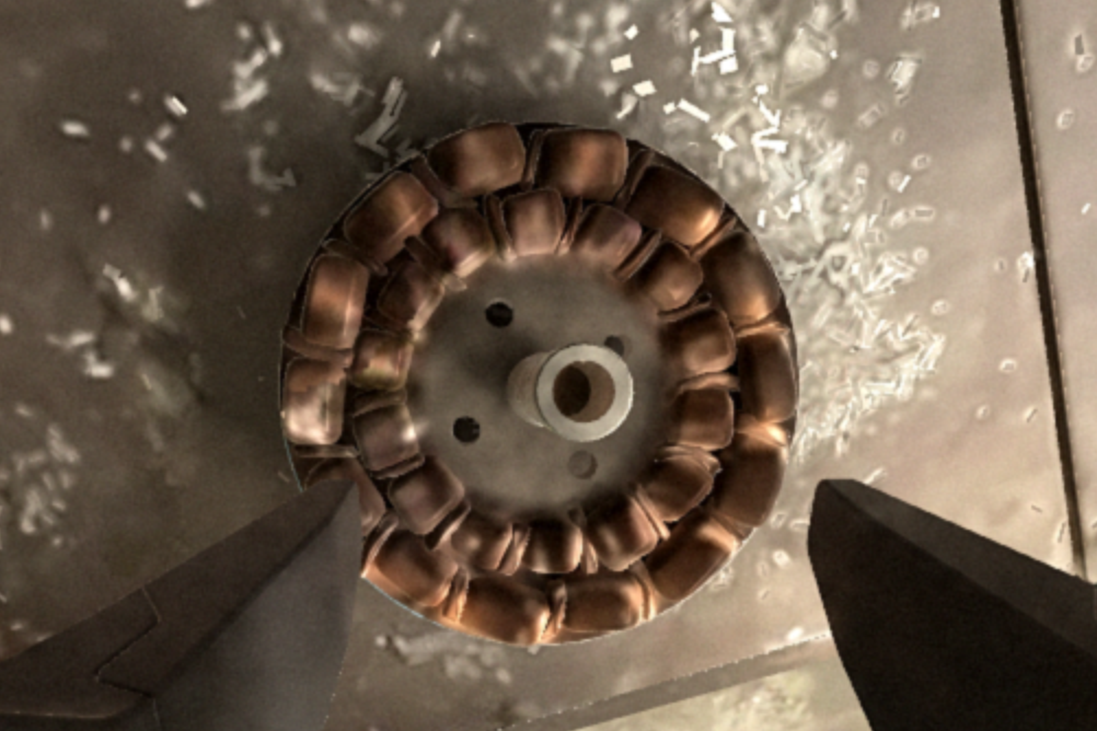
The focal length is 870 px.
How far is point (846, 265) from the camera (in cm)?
26.0
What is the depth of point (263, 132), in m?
0.247
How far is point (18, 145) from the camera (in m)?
0.247
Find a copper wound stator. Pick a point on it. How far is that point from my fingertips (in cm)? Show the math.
Where the fingertips would meet: pixel (584, 518), depth ≈ 11.0 cm
Copper wound stator: pixel (386, 386), depth ≈ 22.2 cm
Ahead = object depth - fingertip depth = 22.2 - 11.0 = 11.2 cm
Right of the fingertips ≈ -4.0 cm
Down from the fingertips ≈ -2.5 cm
Straight-line distance = √(ahead² + right² + down²) = √(11.2² + (-4.0)² + (-2.5)²) = 12.2 cm
